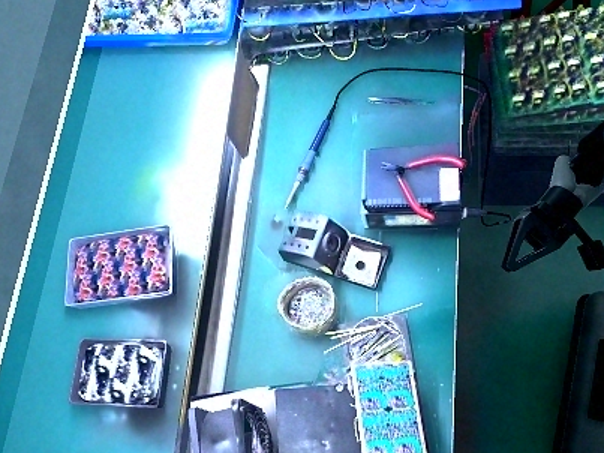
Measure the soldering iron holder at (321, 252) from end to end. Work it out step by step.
True span ≈ 18.9 cm
Opposite edges: (286, 231), (385, 263)
Span in pixels = sqrt((385 - 286)^2 + (263 - 231)^2) = 104 px
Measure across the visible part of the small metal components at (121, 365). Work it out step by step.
True span ≈ 9.4 cm
Opposite edges: (121, 345), (121, 403)
Span in pixels = 403 - 345 = 58 px
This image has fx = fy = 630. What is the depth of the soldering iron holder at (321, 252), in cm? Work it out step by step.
Distance = focal length * true span / span in pixels = 630 * 18.9 / 104 = 114.5 cm
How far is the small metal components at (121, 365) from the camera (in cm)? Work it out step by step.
Distance = focal length * true span / span in pixels = 630 * 9.4 / 58 = 102.1 cm
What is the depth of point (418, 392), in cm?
106.0
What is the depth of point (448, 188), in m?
1.077
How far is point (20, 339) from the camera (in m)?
1.121
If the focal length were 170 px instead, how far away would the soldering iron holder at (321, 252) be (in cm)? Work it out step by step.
Distance = focal length * true span / span in pixels = 170 * 18.9 / 104 = 30.9 cm
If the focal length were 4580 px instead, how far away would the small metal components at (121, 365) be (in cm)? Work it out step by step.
Distance = focal length * true span / span in pixels = 4580 * 9.4 / 58 = 742.3 cm
